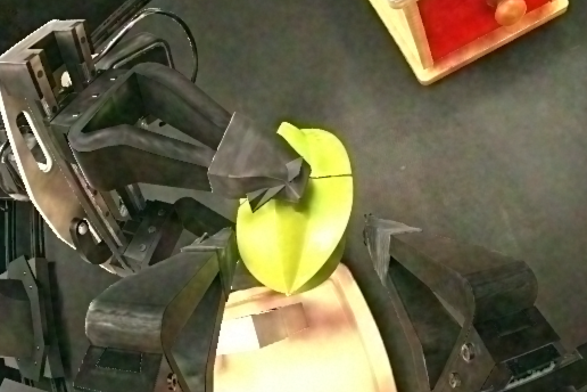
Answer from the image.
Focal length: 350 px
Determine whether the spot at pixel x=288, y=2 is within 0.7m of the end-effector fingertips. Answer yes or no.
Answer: Yes.
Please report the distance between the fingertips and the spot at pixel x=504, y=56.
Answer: Close to 0.209m.
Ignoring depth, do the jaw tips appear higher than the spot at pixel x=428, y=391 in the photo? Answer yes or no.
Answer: Yes.
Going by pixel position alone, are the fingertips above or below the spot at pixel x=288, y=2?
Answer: In the image, the fingertips are below the spot at pixel x=288, y=2.
